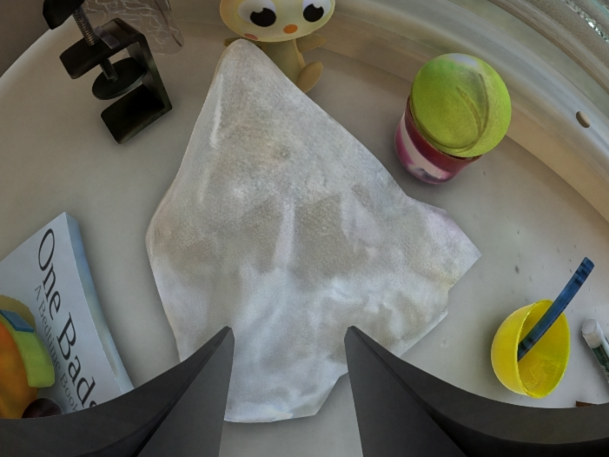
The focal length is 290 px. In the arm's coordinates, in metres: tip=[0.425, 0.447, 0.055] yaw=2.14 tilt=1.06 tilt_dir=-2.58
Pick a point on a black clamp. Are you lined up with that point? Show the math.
Black clamp: at (84, 59)
Going straight down, the gripper lands at: (288, 333)
Gap right in the image ≈ -0.120 m
Gap up in the image ≈ 0.140 m
Image right, in the arm's axes = (cos(yaw), sin(yaw)) = (cos(2.14), sin(2.14)) = (-0.539, 0.842)
Image up, in the arm's axes = (-sin(yaw), cos(yaw)) = (-0.842, -0.539)
Move = gap right × image right + gap up × image up = -0.120 × (-0.539, 0.842) + 0.140 × (-0.842, -0.539) = (-0.053, -0.176) m
Target = tip + move = (0.425, 0.447) + (-0.053, -0.176) = (0.372, 0.271) m
Distance to move = √((-0.053)² + (-0.176)²) = 0.184 m
Lined up (within 0.02 m)? 0.184 ≥ 0.02, so no
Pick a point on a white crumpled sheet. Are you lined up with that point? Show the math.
White crumpled sheet: at (287, 187)
Going straight down, the gripper lands at: (288, 333)
Gap right in the image ≈ -0.002 m
Gap up in the image ≈ 0.066 m
Image right, in the arm's axes = (cos(yaw), sin(yaw)) = (cos(2.14), sin(2.14)) = (-0.539, 0.842)
Image up, in the arm's axes = (-sin(yaw), cos(yaw)) = (-0.842, -0.539)
Move = gap right × image right + gap up × image up = -0.002 × (-0.539, 0.842) + 0.066 × (-0.842, -0.539) = (-0.054, -0.037) m
Target = tip + move = (0.425, 0.447) + (-0.054, -0.037) = (0.371, 0.410) m
Distance to move = √((-0.054)² + (-0.037)²) = 0.065 m
Lined up (within 0.02 m)? 0.065 ≥ 0.02, so no
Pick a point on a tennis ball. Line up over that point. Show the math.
Tennis ball: at (457, 93)
Going straight down, the gripper lands at: (288, 333)
Gap right in the image ≈ 0.080 m
Gap up in the image ≈ 0.102 m
Image right, in the arm's axes = (cos(yaw), sin(yaw)) = (cos(2.14), sin(2.14)) = (-0.539, 0.842)
Image up, in the arm's axes = (-sin(yaw), cos(yaw)) = (-0.842, -0.539)
Move = gap right × image right + gap up × image up = 0.080 × (-0.539, 0.842) + 0.102 × (-0.842, -0.539) = (-0.129, 0.012) m
Target = tip + move = (0.425, 0.447) + (-0.129, 0.012) = (0.296, 0.459) m
Distance to move = √((-0.129)² + 0.012²) = 0.130 m
Lined up to begin with (within 0.02 m)? 0.130 ≥ 0.02, so no
